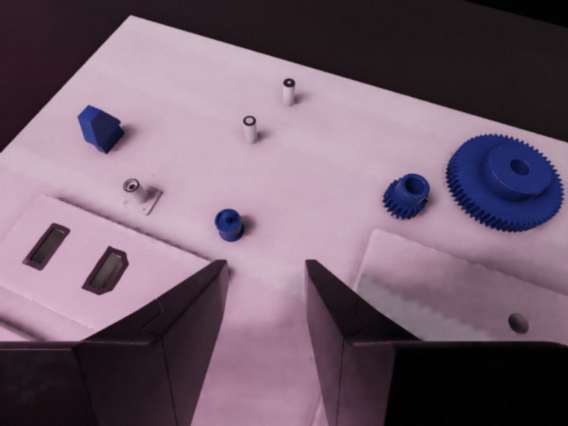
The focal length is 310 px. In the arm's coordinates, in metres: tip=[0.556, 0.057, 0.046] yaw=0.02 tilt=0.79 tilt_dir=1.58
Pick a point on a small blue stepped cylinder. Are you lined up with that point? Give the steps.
Small blue stepped cylinder: pixel (229, 220)
Spot straight below the gripper: (270, 295)
Gap right in the picture ~ -0.022 m
Gap up in the picture ~ 0.035 m
Picture right, in the arm's axes = (cos(yaw), sin(yaw)) = (cos(0.02), sin(0.02)) = (1.000, 0.020)
Picture up, in the arm's axes = (-sin(yaw), cos(yaw)) = (-0.020, 1.000)
Move = gap right * picture right + gap up * picture up = -0.022 * (1.000, 0.020) + 0.035 * (-0.020, 1.000) = (-0.023, 0.035) m
New position = tip + move = (0.556, 0.057) + (-0.023, 0.035) = (0.533, 0.092) m
Length of the move = sqrt((-0.023)**2 + 0.035**2) = 0.042 m
Lined up (within 0.02 m)? 0.042 >= 0.02, so no
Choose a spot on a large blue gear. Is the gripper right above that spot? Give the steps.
Large blue gear: pixel (522, 192)
Spot straight below the gripper: (270, 295)
Gap right in the picture ~ 0.133 m
Gap up in the picture ~ 0.050 m
Picture right, in the arm's axes = (cos(yaw), sin(yaw)) = (cos(0.02), sin(0.02)) = (1.000, 0.020)
Picture up, in the arm's axes = (-sin(yaw), cos(yaw)) = (-0.020, 1.000)
Move = gap right * picture right + gap up * picture up = 0.133 * (1.000, 0.020) + 0.050 * (-0.020, 1.000) = (0.132, 0.053) m
New position = tip + move = (0.556, 0.057) + (0.132, 0.053) = (0.688, 0.110) m
Length of the move = sqrt(0.132**2 + 0.053**2) = 0.142 m
Lined up (within 0.02 m)? 0.142 >= 0.02, so no
